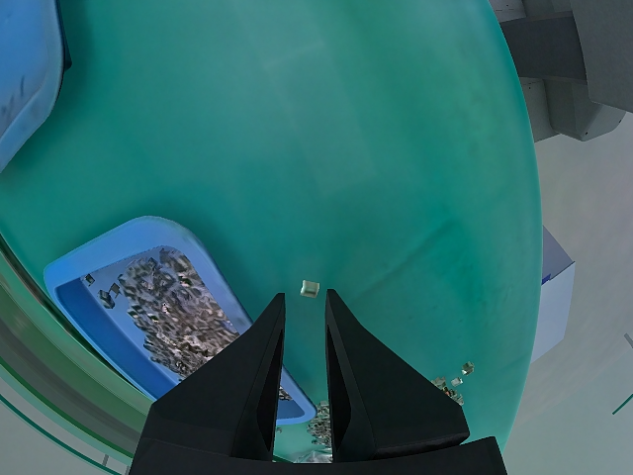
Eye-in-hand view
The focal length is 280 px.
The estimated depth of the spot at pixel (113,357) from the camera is 12.7 cm.
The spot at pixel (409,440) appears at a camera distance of 3.6 cm.
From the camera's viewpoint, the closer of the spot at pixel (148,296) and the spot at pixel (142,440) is the spot at pixel (142,440).
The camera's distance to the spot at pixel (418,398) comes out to 4.5 cm.
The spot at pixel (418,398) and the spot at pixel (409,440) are 1.1 cm apart.
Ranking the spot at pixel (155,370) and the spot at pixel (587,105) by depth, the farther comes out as the spot at pixel (587,105).
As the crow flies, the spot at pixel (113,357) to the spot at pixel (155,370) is 3.4 cm.
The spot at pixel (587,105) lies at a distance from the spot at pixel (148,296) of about 78.1 cm.
